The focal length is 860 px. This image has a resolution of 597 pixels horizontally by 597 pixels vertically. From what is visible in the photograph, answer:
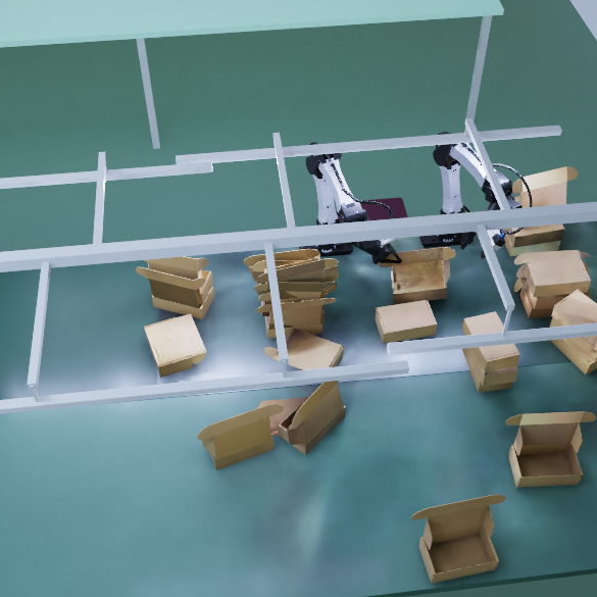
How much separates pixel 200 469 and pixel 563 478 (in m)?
1.077

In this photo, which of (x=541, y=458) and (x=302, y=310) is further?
(x=302, y=310)

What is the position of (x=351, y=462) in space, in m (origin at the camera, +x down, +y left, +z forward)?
(0.498, -0.161, 2.633)

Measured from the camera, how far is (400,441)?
8.803ft

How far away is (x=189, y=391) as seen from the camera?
2.084 m

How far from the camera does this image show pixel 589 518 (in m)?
2.505

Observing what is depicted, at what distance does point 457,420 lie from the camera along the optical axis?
107.58 inches

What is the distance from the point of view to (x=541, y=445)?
2.613m

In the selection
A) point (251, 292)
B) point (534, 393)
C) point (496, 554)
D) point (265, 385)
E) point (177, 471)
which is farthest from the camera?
point (251, 292)

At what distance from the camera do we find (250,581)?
2386mm

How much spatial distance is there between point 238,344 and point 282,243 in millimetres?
701

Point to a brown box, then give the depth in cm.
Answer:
(534, 450), 263.3 cm

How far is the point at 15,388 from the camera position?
2.826 metres

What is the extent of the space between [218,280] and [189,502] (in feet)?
2.939

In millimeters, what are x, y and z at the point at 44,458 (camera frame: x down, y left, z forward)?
(488, 774, 2648)

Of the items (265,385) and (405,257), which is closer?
(265,385)

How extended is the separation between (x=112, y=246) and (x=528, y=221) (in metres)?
1.137

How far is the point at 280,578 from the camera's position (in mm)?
2391
